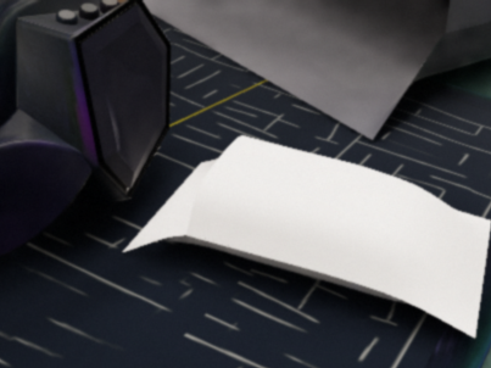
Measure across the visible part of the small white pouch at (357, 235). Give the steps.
Physical span ≈ 13.6 cm
Edge pixels: (175, 191), (484, 267)
Apparent span = √((484 - 175)² + (267 - 191)²) = 318 px
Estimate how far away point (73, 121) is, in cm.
25.2
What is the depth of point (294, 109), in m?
0.405
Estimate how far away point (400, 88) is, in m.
0.432
